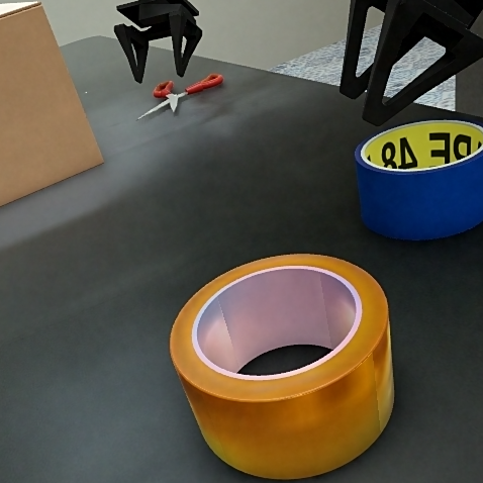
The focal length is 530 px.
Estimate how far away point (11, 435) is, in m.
0.306
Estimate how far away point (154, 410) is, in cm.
29.3
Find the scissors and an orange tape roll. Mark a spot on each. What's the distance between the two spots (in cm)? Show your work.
Scissors: at (210, 80), depth ≈ 79.6 cm
Orange tape roll: at (209, 350), depth ≈ 26.8 cm
Difference in the image plane ≈ 36.0 cm
Depth difference = 79.6 − 26.8 = 52.8 cm
Total distance = √(difference in the image plane² + depth difference²) = √(36.0² + 52.8²) = 63.9 cm
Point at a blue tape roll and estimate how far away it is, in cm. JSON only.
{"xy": [405, 187], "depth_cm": 33.8}
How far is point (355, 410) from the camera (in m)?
0.220
